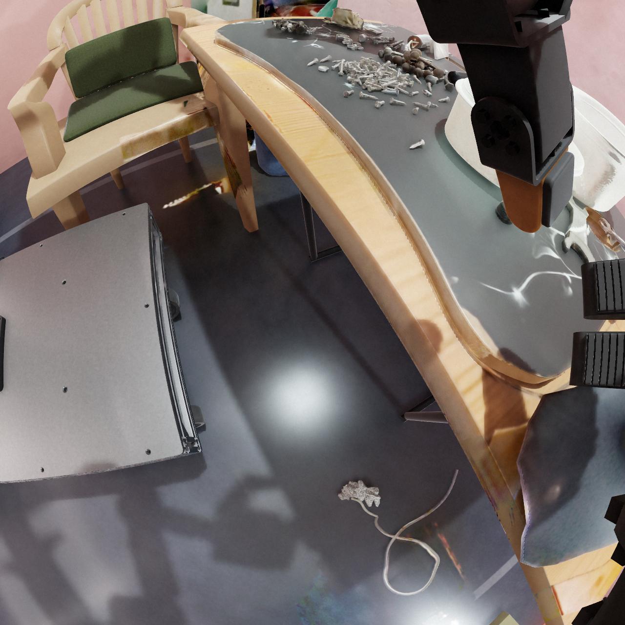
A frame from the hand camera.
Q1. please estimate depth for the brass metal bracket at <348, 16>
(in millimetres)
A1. 355 mm

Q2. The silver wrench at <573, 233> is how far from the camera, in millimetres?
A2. 203 mm

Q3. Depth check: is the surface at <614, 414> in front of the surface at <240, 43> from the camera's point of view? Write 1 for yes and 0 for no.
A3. 1

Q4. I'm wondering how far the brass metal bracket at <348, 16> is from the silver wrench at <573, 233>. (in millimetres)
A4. 494 mm

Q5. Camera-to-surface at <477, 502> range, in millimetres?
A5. 770 mm

